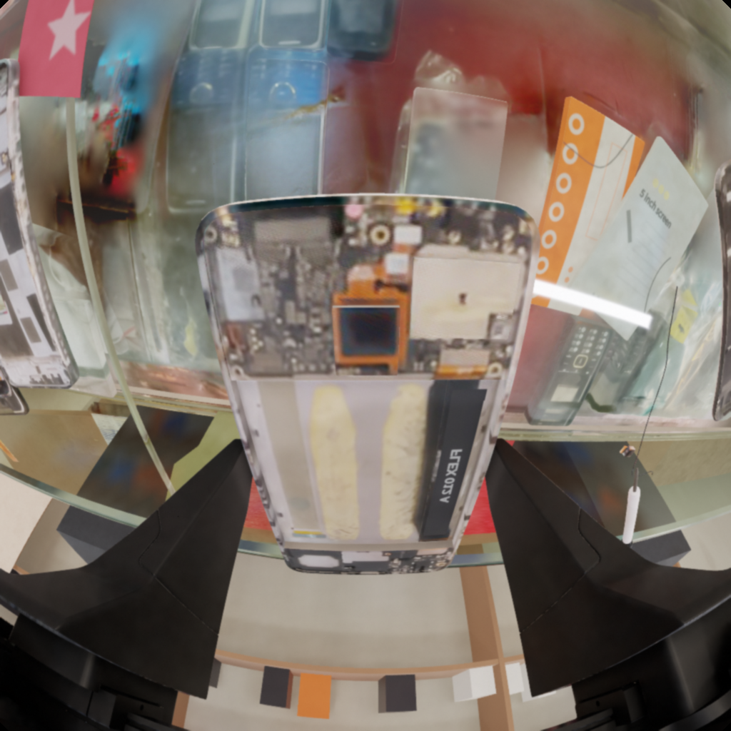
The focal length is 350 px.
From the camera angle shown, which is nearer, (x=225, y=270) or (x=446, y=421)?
(x=225, y=270)

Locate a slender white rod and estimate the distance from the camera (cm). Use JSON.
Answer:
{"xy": [629, 527], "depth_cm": 17.9}

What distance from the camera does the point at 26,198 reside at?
79 mm

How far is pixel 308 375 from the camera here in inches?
3.07

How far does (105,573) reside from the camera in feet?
0.15

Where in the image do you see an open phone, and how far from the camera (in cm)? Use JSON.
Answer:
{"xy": [397, 333], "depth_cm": 7.1}

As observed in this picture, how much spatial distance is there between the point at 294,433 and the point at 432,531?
0.07 metres

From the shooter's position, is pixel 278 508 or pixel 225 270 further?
pixel 278 508

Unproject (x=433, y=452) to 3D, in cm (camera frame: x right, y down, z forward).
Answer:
(1.9, 2.4, 9.5)

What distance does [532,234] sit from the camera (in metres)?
0.06

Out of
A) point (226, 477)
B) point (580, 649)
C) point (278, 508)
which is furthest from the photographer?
point (278, 508)

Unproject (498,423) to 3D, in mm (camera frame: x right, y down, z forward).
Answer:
(34, 15, 85)

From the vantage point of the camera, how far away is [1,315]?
0.10 m

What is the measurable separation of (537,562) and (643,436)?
12.8cm

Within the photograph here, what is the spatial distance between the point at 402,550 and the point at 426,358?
0.273 ft

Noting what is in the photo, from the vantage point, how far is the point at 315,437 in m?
0.09

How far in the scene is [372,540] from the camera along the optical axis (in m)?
0.12

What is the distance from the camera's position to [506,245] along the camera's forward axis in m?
0.06
